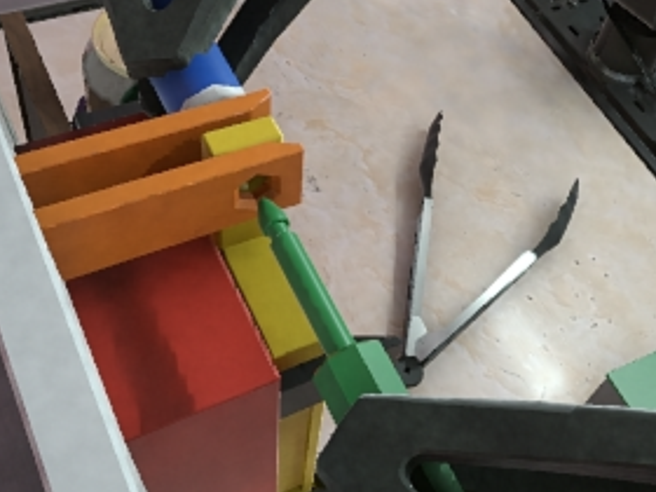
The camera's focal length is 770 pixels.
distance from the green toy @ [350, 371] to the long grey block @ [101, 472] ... 4 cm
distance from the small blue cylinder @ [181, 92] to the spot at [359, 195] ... 49 cm
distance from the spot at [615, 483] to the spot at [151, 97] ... 14 cm
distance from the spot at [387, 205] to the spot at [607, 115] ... 25 cm
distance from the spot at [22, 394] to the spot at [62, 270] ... 4 cm
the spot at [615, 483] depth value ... 13 cm
